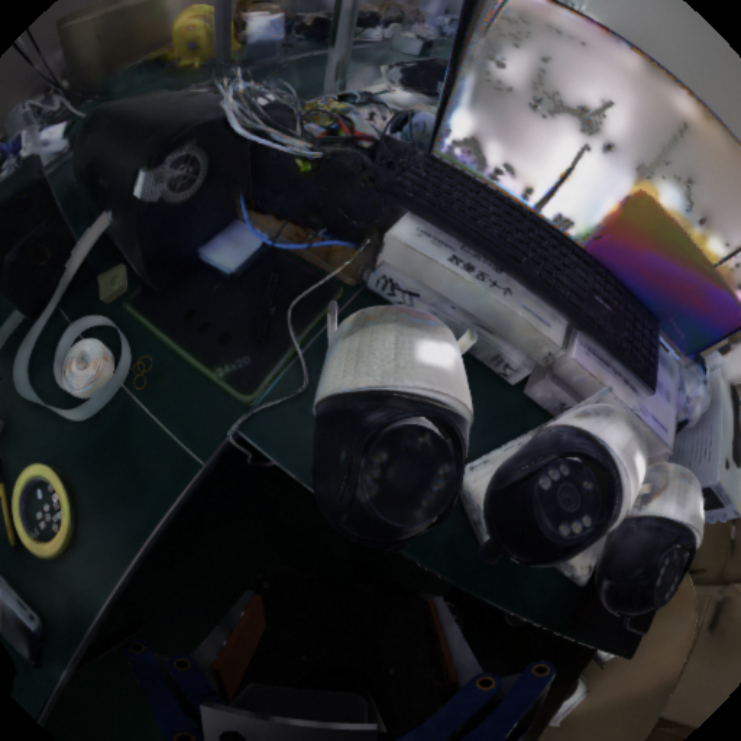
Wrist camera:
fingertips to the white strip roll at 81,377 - 38.0 cm.
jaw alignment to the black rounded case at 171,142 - 19.2 cm to the left / 35.5 cm up.
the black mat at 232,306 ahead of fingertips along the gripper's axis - 23.3 cm.
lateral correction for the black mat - Left.
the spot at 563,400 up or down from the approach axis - Up.
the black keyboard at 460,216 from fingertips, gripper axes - 12.2 cm to the right / 31.8 cm up / 20.6 cm forward.
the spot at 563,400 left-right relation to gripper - Right.
